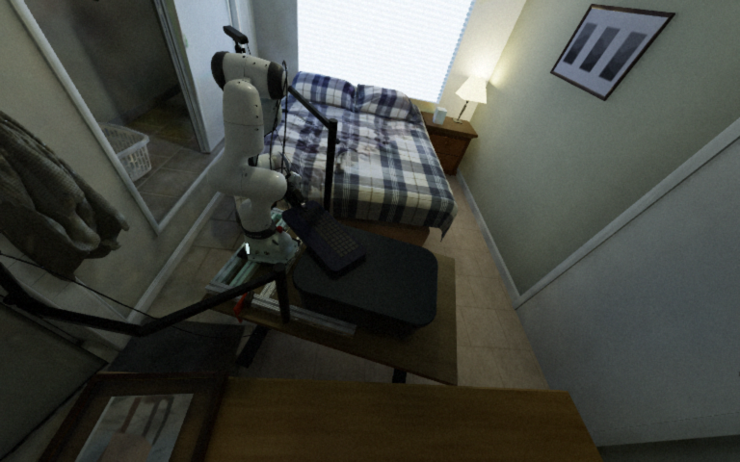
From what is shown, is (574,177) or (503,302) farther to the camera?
(503,302)

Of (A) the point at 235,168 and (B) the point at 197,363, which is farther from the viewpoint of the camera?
(B) the point at 197,363

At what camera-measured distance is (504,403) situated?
739mm

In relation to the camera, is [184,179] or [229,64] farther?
[184,179]

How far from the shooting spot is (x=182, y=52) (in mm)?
1659

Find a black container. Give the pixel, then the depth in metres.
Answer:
[379,292], 0.858 metres

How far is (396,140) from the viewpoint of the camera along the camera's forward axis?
222.9cm

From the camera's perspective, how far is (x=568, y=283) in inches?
63.73

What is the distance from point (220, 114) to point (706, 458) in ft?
11.704

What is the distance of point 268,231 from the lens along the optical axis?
0.976m

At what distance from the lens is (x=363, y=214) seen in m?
1.746

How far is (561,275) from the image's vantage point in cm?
167.3

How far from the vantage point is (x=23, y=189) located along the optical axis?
30.49 inches

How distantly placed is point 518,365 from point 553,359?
21.7 cm

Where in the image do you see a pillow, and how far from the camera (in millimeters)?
[378,105], 2524 millimeters

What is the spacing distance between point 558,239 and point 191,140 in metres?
3.130

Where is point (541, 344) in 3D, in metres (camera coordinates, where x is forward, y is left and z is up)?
(1.754, -1.225, -0.807)

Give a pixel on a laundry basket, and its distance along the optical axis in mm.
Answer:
(138,172), 1747 mm

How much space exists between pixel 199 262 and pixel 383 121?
2040mm

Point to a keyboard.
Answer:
[312, 225]

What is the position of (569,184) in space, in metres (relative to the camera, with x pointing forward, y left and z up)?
(1.715, -1.393, 0.326)
